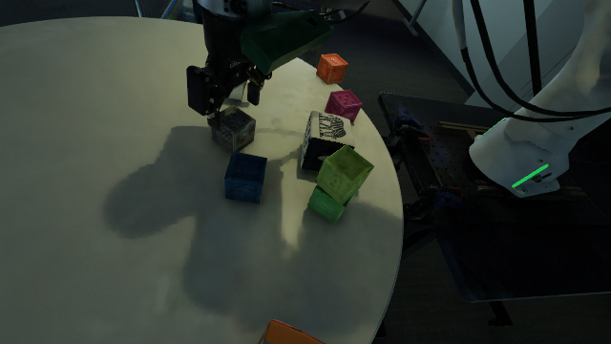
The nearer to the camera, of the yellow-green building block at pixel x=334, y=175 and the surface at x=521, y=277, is the yellow-green building block at pixel x=334, y=175.
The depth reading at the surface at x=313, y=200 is 41.3 centimetres.
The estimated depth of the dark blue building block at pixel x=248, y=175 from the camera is 37.8 centimetres.
